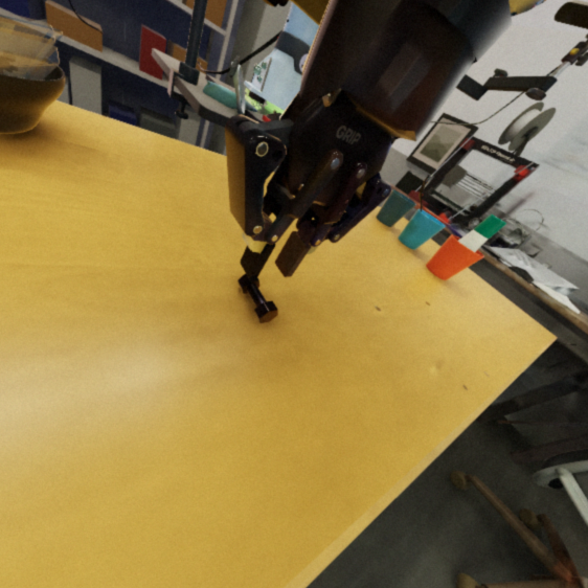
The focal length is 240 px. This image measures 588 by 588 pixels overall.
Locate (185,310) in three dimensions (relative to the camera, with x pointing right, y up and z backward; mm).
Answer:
(-93, -14, -184)

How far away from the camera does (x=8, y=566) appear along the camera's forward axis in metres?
0.070

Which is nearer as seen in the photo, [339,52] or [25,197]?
[339,52]

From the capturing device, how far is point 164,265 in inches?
8.06

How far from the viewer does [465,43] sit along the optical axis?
0.344 feet

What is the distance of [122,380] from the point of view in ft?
0.416

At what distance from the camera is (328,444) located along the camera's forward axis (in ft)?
0.564

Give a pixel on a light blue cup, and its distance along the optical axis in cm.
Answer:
[417,226], 65.1 cm

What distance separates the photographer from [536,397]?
1462mm

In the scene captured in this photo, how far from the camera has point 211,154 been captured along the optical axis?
478 millimetres

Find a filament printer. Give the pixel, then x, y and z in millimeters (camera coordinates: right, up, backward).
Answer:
(448, 175), at (946, 760, -1701)

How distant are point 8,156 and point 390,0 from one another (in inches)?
13.17

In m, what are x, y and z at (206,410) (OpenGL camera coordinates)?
(-0.057, -0.074, -0.142)

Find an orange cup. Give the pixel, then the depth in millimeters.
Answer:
[448,265], 589 millimeters

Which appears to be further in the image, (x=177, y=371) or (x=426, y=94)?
(x=177, y=371)

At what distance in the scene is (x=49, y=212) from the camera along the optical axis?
17.6 centimetres

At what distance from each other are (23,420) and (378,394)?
248 millimetres

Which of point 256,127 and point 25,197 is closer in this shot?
point 256,127

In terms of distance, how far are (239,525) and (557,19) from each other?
40.99 inches

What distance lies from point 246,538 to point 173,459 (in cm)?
5.2
